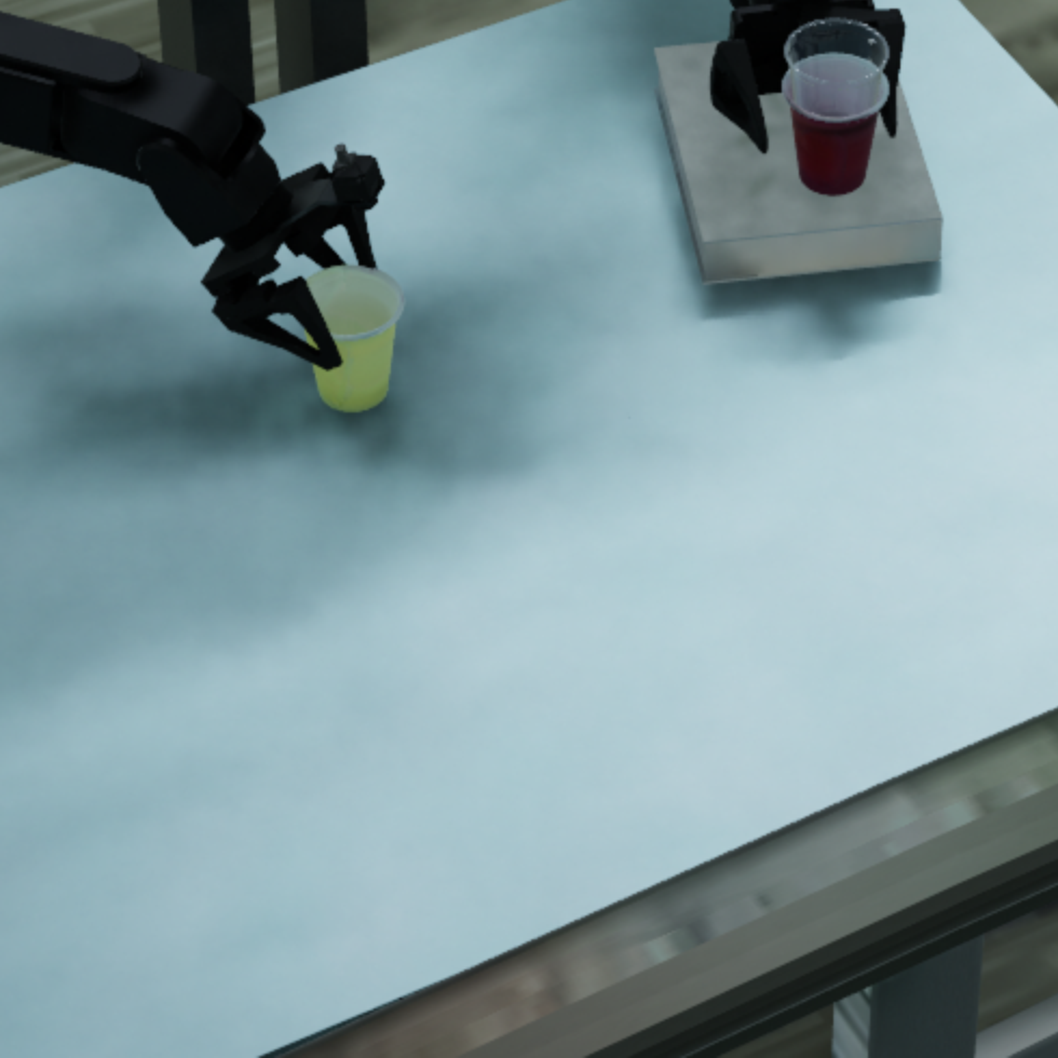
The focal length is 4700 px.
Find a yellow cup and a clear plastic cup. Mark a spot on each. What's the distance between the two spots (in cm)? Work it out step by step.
Yellow cup: pixel (357, 301), depth ≈ 318.1 cm
Clear plastic cup: pixel (823, 44), depth ≈ 327.2 cm
Gap in the image plane ≈ 36.4 cm
Depth gap = 327.2 - 318.1 = 9.1 cm
Distance = sqrt(gap in the image plane^2 + depth gap^2) = sqrt(36.4^2 + 9.1^2) = 37.5 cm
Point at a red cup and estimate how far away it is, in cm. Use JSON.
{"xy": [828, 173], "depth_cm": 327.6}
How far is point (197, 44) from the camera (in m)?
3.506
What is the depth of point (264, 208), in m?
3.089
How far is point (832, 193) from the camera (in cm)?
329.0
